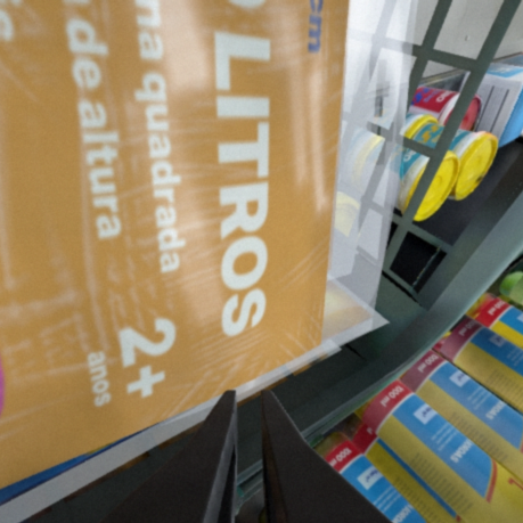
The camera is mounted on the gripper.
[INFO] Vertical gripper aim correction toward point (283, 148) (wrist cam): Up
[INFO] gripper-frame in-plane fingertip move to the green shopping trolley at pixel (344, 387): Right 6.0 cm and down 7.6 cm
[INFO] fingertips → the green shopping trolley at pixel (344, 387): 14.2 cm
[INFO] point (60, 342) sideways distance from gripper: Left 6.4 cm
